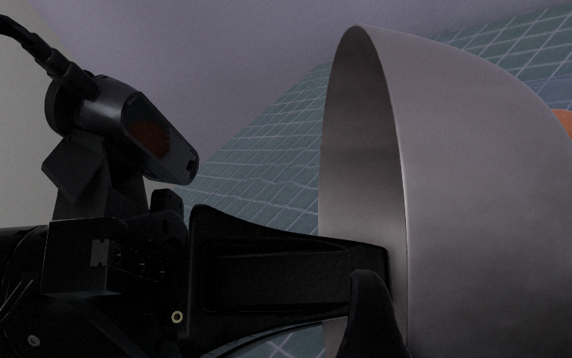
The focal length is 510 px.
Between the spot at column 450, row 37 and the spot at column 120, row 151, the object deeper in the scene is the spot at column 450, row 37.
In camera coordinates, the spot at column 432, row 329 has a depth of 8.3 cm.
The spot at column 477, row 7 sits 77.4 cm from the camera.
